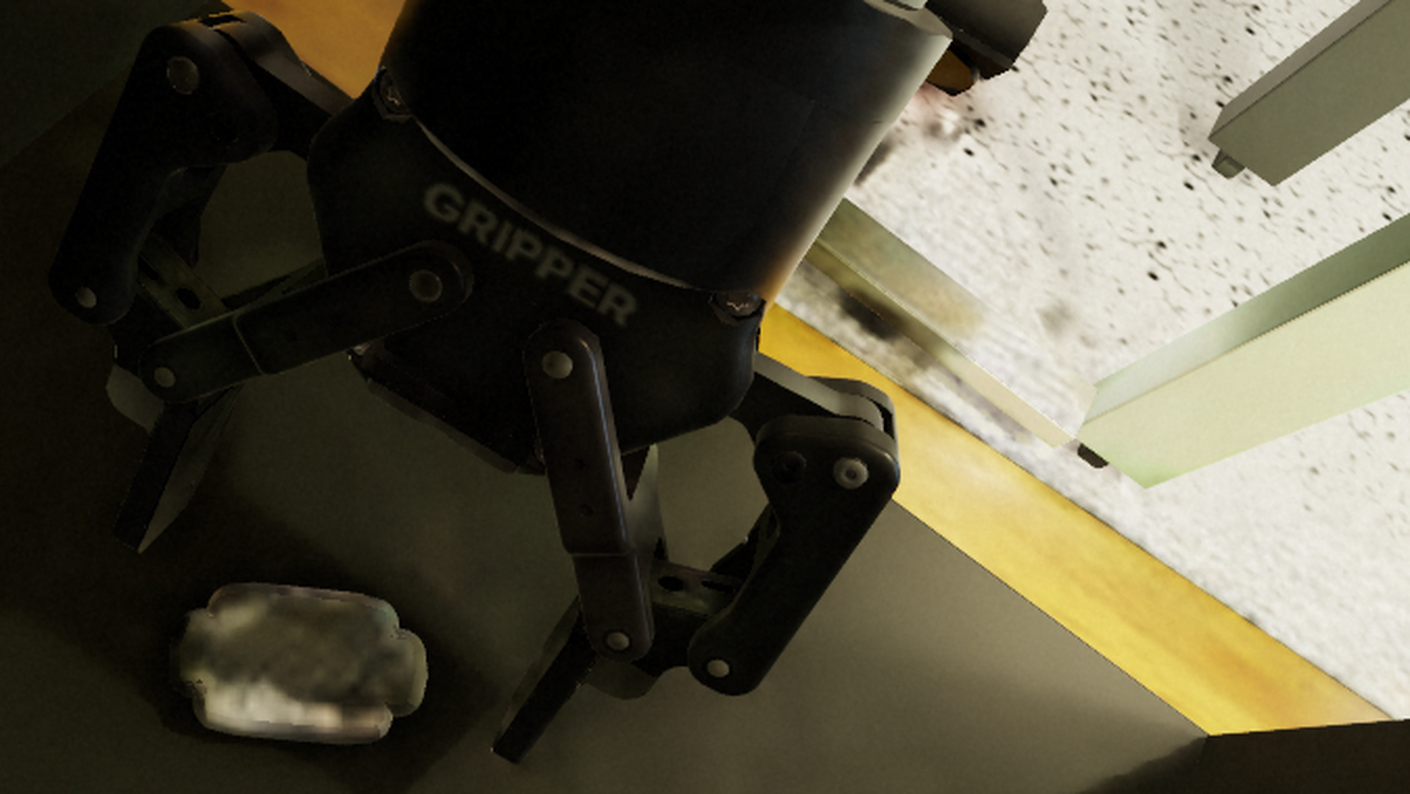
Prompt: Depth to the grey stone at (295, 686), please. (in cm)
Response: 23.4

Prompt: The grey stone at (295, 686) — how wide is it in reality (cm)?
Response: 3.2

Prompt: how long is the grey stone at (295, 686)
(in cm)
Response: 5.4

